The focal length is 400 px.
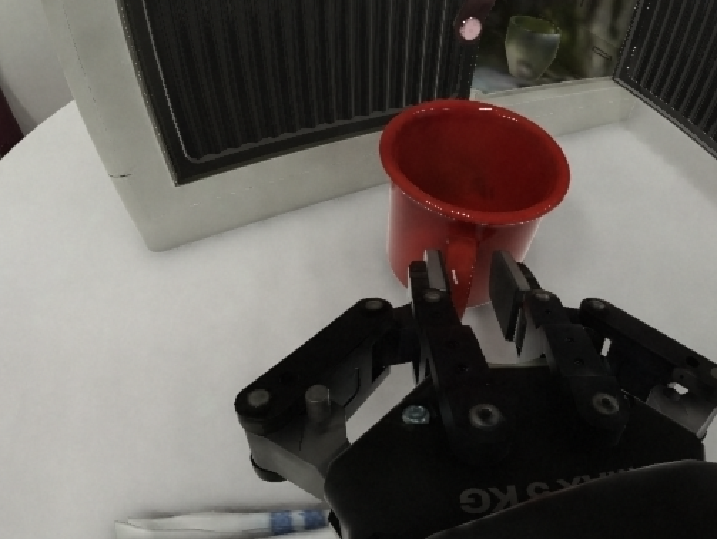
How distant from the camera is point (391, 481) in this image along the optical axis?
0.067 meters

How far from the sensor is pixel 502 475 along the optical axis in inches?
2.58

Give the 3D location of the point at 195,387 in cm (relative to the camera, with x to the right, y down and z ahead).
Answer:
(-8.4, 6.2, 19.3)

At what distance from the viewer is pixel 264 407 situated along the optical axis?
8.2 cm

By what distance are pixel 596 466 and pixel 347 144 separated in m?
0.217

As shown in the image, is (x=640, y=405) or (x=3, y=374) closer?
(x=640, y=405)

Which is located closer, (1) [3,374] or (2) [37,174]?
(1) [3,374]

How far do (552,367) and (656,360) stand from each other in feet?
0.116

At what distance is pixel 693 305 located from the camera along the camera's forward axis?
0.207 meters

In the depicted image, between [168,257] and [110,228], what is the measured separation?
65 mm

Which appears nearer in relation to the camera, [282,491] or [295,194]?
[282,491]

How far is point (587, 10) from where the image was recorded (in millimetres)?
325

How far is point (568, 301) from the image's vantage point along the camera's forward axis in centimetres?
21.8

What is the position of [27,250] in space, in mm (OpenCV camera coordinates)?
(-263, -5, 247)

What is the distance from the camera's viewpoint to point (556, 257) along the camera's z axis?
23.7cm

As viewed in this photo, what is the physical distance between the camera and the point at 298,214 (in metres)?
0.263
